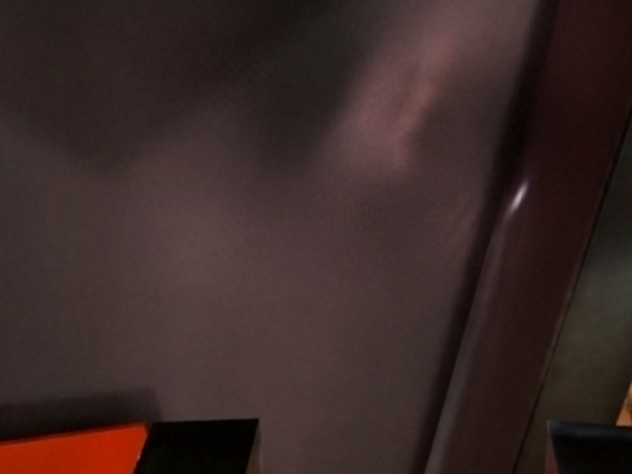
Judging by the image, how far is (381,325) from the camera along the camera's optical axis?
25.5 cm

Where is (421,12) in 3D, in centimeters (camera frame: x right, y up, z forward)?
(2.0, 4.3, 22.0)

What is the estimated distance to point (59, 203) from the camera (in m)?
0.247

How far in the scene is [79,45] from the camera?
0.753ft

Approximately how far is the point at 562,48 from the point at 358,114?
46mm

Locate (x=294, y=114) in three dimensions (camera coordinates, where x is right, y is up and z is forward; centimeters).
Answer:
(-0.4, 2.4, 23.3)

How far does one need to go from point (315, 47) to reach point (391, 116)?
20 mm

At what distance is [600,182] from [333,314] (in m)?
0.105

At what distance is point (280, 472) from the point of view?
277mm

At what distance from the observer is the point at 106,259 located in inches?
9.94

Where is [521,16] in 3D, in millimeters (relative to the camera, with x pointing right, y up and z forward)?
(39, 42, 219)

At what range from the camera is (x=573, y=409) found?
174mm

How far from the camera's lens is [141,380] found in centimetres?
26.7

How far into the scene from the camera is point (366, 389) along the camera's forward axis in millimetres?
264

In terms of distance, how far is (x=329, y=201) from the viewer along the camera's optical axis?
9.50 inches

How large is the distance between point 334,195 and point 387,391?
0.165 feet
